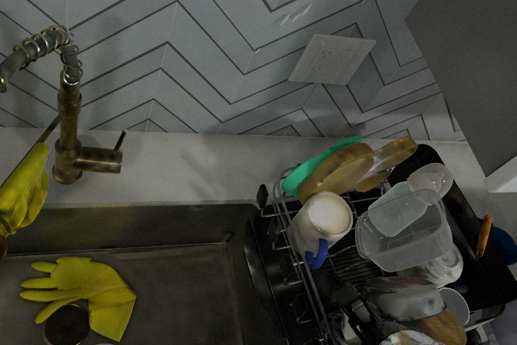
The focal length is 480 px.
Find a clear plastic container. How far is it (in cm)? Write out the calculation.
Location: (398, 247)
Edges: (357, 247), (446, 217)
Size in the image = sqrt((446 - 357)**2 + (247 - 217)**2) = 94 px
Physical size ~ 15.4 cm
Depth = focal length * physical size / size in the image = 480 * 15.4 / 94 = 78.6 cm
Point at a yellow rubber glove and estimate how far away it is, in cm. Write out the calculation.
Location: (108, 316)
Edges: (23, 281), (133, 305)
Size in the image = sqrt((133 - 23)**2 + (305 - 281)**2) = 113 px
Physical size ~ 21.6 cm
Depth = focal length * physical size / size in the image = 480 * 21.6 / 113 = 91.8 cm
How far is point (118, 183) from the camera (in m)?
0.867
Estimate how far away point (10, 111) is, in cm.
83.2
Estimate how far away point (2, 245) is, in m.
0.637
